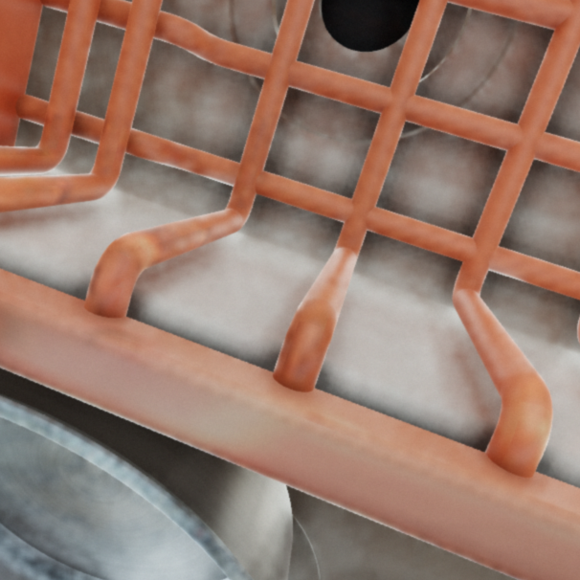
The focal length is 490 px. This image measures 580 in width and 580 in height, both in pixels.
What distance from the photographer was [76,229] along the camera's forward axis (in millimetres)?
67

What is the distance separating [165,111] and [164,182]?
0.050ft

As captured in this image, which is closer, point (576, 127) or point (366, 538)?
point (576, 127)

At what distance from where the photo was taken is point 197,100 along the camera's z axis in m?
0.102

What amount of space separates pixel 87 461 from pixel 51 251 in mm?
65

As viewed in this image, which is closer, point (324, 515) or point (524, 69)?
point (524, 69)

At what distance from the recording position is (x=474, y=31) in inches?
3.67

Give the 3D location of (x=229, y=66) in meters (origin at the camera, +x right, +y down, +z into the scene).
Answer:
(-0.010, -0.037, 0.081)

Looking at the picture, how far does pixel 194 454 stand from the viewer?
0.230 ft

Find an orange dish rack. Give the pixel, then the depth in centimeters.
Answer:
[172,387], 4.2 centimeters

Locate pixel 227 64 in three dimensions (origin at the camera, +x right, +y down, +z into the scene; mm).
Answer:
(-11, -38, 81)

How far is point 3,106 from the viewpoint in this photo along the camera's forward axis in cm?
7.8

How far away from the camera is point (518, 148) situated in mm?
75

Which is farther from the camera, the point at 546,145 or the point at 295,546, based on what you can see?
the point at 295,546

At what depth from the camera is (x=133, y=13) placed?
2.83 inches

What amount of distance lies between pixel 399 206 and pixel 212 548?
0.228ft

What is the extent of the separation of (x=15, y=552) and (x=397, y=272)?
4.65 inches

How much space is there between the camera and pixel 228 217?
76mm
